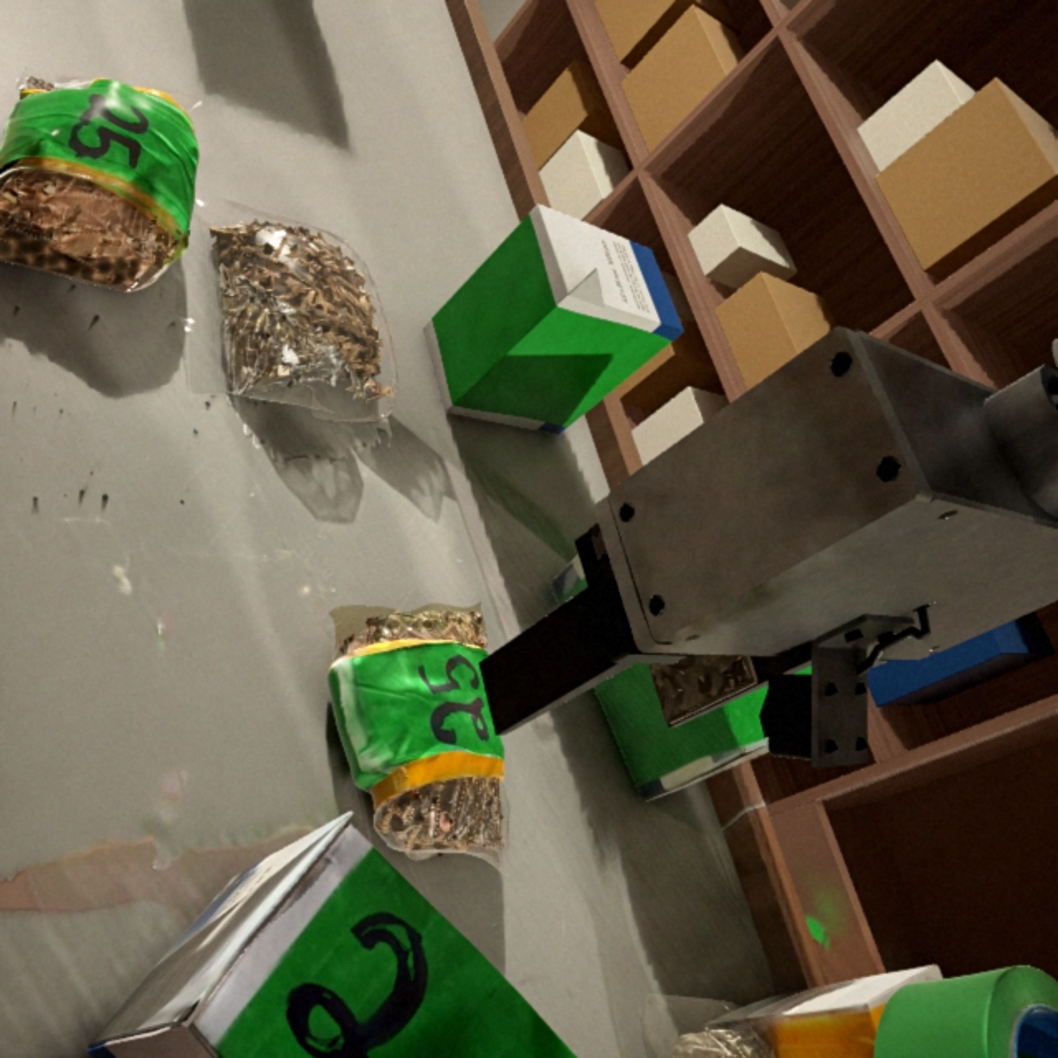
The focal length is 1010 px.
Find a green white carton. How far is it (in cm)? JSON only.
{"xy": [561, 290], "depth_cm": 51.9}
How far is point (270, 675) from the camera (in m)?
0.429
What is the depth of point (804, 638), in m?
0.285
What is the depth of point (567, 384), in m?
0.592
